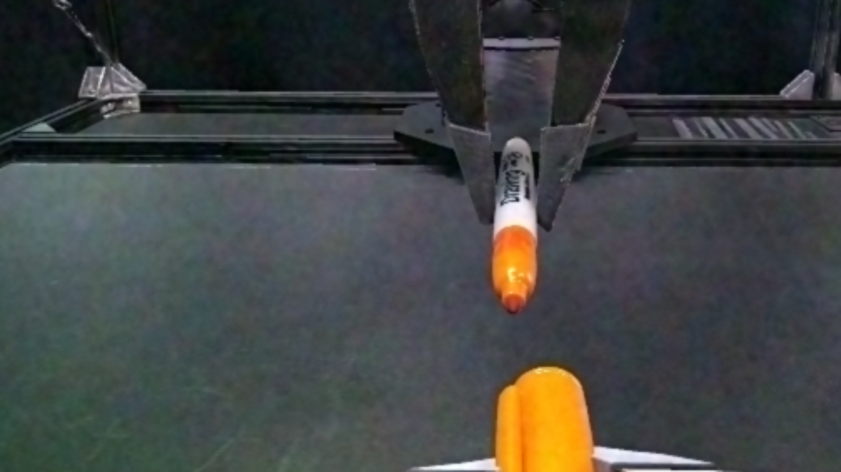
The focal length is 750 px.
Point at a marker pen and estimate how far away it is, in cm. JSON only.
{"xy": [513, 276], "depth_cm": 17.8}
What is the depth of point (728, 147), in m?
0.628
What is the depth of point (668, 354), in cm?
35.8
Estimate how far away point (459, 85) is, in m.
0.218
